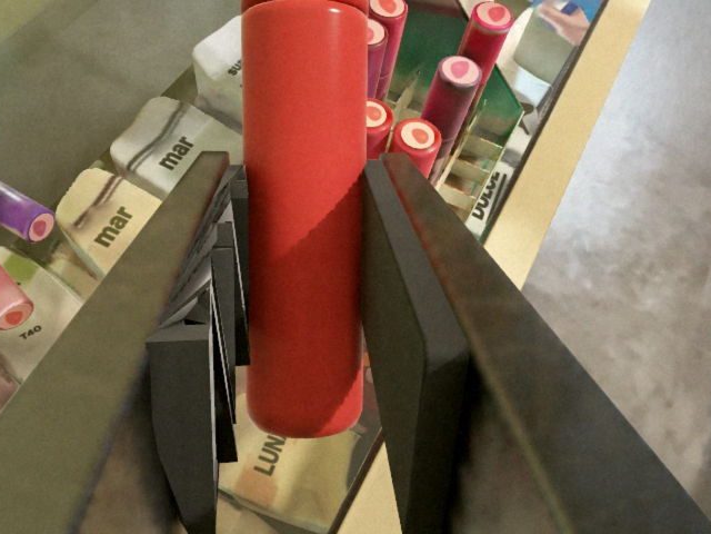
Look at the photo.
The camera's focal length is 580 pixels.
From the lens, pixel (507, 418) is about 3.3 centimeters away.
Looking at pixel (290, 297) and pixel (582, 465), the one further back is pixel (290, 297).
The segment joining pixel (31, 229) and pixel (19, 298) has a length of 3.5 centimeters.
When pixel (239, 363) and pixel (31, 229) are compared by camera distance, the farther is pixel (31, 229).
The distance between the lens and pixel (159, 455) is 3.9 centimeters.
